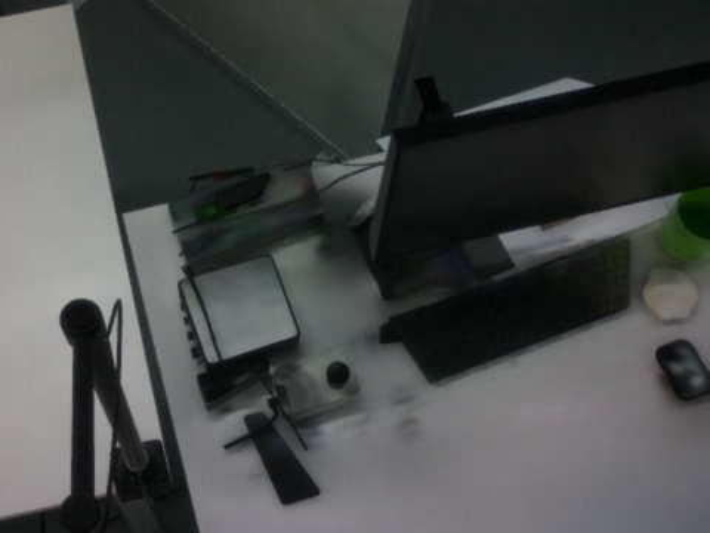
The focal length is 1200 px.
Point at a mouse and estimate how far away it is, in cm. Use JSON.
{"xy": [695, 387], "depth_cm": 174.5}
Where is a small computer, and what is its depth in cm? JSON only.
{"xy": [246, 299], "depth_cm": 176.7}
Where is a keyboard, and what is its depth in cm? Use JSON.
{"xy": [487, 335], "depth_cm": 178.4}
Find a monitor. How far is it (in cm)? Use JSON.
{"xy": [555, 169], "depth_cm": 159.1}
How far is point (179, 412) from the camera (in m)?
1.76
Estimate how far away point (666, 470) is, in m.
1.73
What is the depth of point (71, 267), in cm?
180.1
